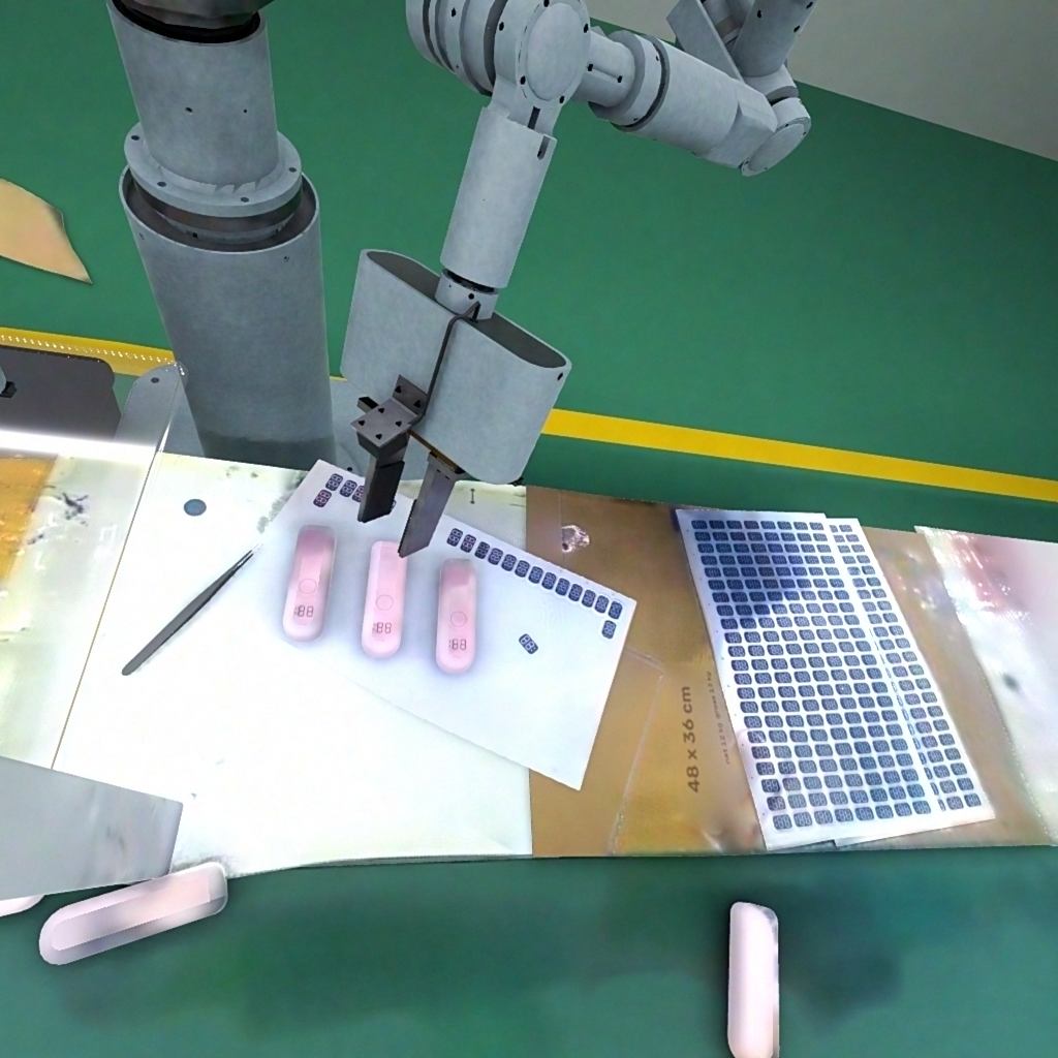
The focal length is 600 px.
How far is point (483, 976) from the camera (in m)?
0.411
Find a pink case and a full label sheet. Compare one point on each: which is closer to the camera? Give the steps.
Pink case: pixel (316, 588), depth ≈ 47.2 cm
Full label sheet: pixel (804, 613), depth ≈ 60.6 cm
Depths: 47.2 < 60.6
Closer to the camera: pink case
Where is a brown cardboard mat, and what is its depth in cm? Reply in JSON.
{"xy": [690, 748], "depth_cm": 51.0}
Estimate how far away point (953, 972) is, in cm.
49.0
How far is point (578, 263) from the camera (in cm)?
200.5
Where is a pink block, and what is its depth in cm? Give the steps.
Position in the image: (746, 1026)
Opposite edges: (729, 979), (778, 979)
Apparent span = 778 - 729 = 49 px
Real span ≈ 3.4 cm
Depth = focal length * real span / apparent span = 600 * 3.4 / 49 = 41.6 cm
